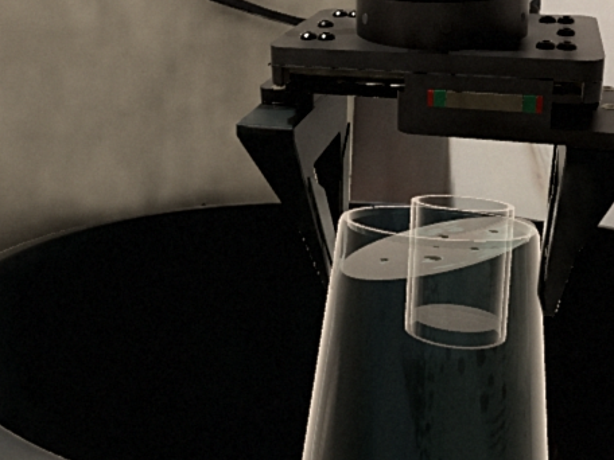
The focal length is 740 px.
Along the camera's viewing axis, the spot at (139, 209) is 32.2 cm out.
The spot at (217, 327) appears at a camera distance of 34.7 cm.
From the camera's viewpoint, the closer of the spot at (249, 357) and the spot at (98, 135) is the spot at (98, 135).
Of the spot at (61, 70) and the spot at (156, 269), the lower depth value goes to the spot at (61, 70).
